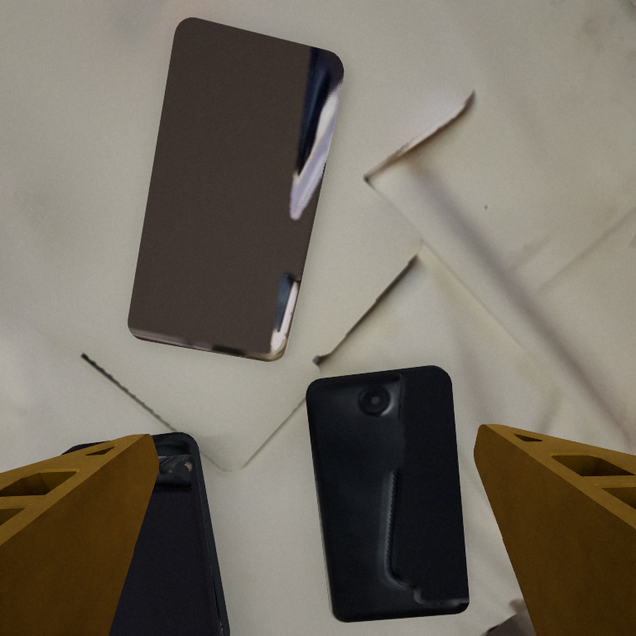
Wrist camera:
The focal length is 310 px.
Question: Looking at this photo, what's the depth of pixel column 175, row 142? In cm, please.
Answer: 12.8

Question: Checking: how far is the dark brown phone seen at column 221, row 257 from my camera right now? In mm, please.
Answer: 134

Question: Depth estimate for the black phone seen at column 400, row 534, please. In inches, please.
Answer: 6.0

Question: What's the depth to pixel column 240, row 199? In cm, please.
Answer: 13.0

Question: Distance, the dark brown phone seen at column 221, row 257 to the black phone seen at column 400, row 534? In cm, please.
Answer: 15.9

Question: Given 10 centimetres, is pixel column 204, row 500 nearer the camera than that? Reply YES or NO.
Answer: NO

